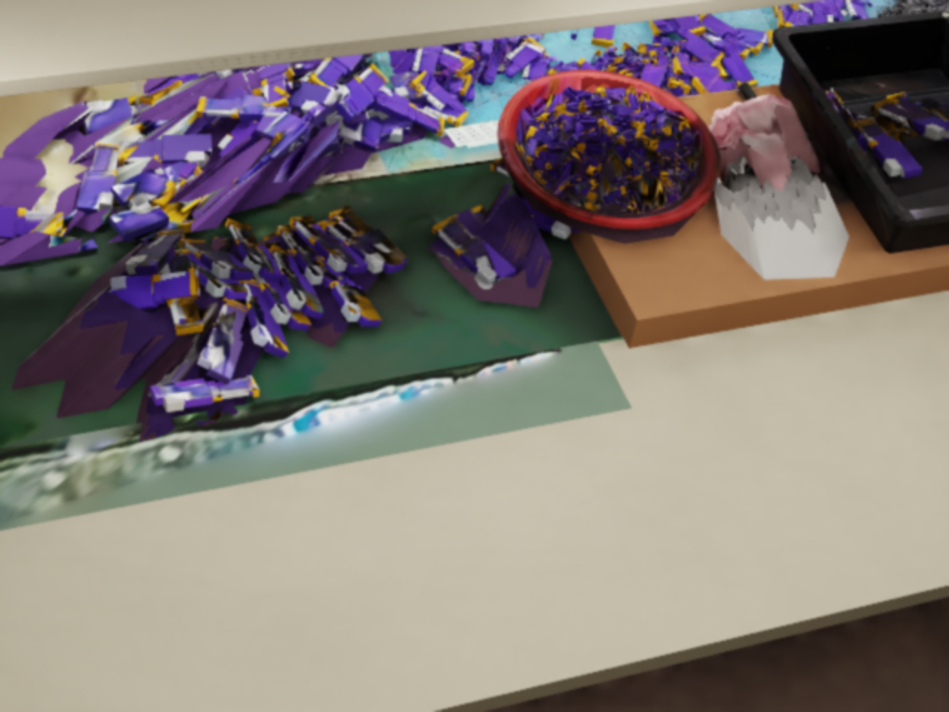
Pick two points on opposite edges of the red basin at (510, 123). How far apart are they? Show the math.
Physical size ≈ 32.1 cm
Opposite edges: (501, 113), (714, 184)
Size in pixels = √((714 − 501)² + (184 − 113)²) = 225 px
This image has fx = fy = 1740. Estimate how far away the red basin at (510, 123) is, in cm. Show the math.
Depth = focal length × physical size ÷ size in pixels = 1740 × 32.1 ÷ 225 = 248.2 cm
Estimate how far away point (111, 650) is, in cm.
195.1
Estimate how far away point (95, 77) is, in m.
1.455
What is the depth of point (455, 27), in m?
1.551
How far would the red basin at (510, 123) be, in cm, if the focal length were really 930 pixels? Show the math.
Depth = focal length × physical size ÷ size in pixels = 930 × 32.1 ÷ 225 = 132.7 cm
